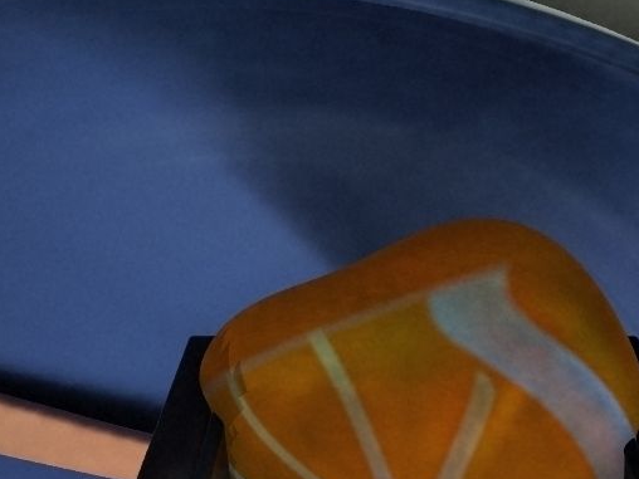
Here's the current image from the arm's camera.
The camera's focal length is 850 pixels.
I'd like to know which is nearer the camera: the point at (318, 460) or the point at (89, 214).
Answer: the point at (318, 460)
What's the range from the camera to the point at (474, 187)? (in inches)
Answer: 5.4 inches
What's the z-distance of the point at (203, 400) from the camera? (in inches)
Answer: 4.0 inches
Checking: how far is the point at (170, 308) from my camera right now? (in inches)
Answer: 6.3 inches
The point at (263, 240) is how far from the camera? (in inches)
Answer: 5.8 inches
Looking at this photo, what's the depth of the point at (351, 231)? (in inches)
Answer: 5.7 inches
